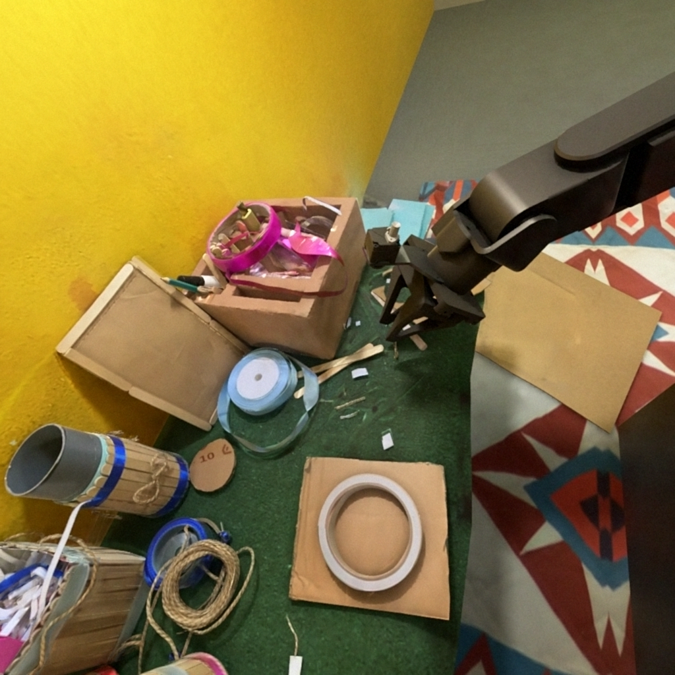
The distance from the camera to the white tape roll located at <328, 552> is 0.33 metres.
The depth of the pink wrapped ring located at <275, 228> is 0.45 metres.
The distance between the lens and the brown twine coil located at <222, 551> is 0.35 metres.
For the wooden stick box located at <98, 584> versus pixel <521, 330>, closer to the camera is the wooden stick box located at <98, 584>.
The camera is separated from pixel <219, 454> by 0.43 metres.
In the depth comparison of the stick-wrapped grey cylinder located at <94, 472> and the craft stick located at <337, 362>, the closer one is the stick-wrapped grey cylinder.
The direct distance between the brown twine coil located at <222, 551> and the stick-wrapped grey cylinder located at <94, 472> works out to 0.14 metres.
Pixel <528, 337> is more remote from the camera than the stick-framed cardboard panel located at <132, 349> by 0.31 metres.
